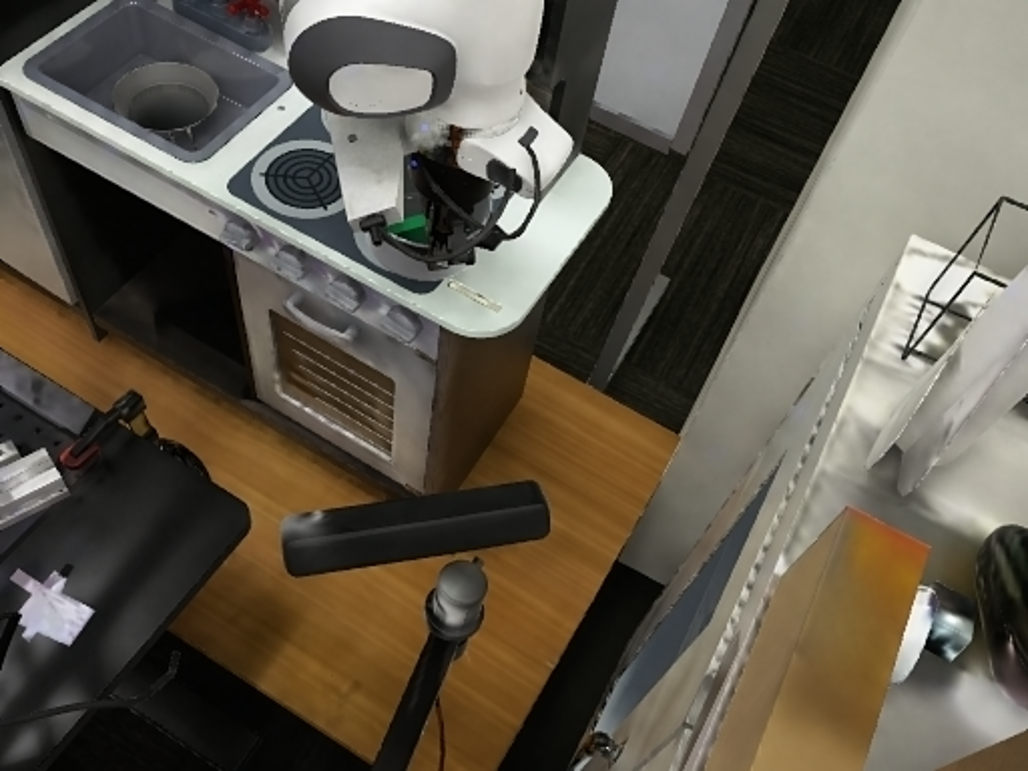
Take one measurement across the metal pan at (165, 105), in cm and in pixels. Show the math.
Real size ≈ 11.1 cm
Opposite edges: (124, 75), (208, 117)
Size in the image = √((208 - 124)² + (117 - 75)²) = 94 px
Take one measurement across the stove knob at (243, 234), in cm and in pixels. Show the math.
Real size ≈ 4.1 cm
Opposite edges: (224, 225), (258, 242)
Size in the image = √((258 - 224)² + (242 - 225)²) = 38 px
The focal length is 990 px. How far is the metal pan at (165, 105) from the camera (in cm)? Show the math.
Depth = focal length · real size / size in the image = 990 · 11.1 / 94 = 116.9 cm
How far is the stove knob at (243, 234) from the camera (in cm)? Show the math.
Depth = focal length · real size / size in the image = 990 · 4.1 / 38 = 106.8 cm
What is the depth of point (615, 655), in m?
1.706
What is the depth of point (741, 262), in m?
2.256
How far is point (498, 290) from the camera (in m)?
1.025
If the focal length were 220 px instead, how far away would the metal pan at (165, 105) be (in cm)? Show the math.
Depth = focal length · real size / size in the image = 220 · 11.1 / 94 = 26.0 cm
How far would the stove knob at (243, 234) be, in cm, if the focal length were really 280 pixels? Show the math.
Depth = focal length · real size / size in the image = 280 · 4.1 / 38 = 30.2 cm
